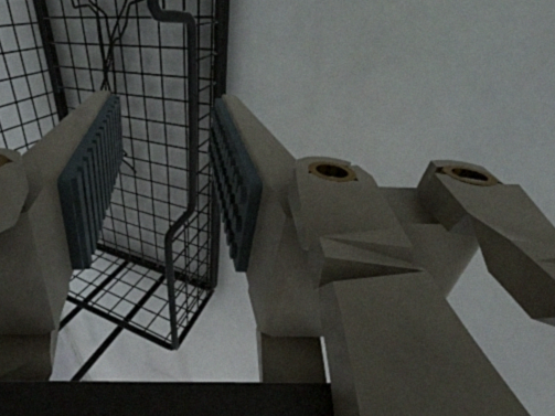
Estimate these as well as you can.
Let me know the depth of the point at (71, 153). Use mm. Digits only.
52
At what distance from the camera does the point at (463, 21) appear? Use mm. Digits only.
140
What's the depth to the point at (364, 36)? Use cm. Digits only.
14.7
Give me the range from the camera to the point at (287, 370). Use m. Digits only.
0.053
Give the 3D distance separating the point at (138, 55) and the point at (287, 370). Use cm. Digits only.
17.4
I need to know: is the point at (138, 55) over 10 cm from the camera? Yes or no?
Yes.
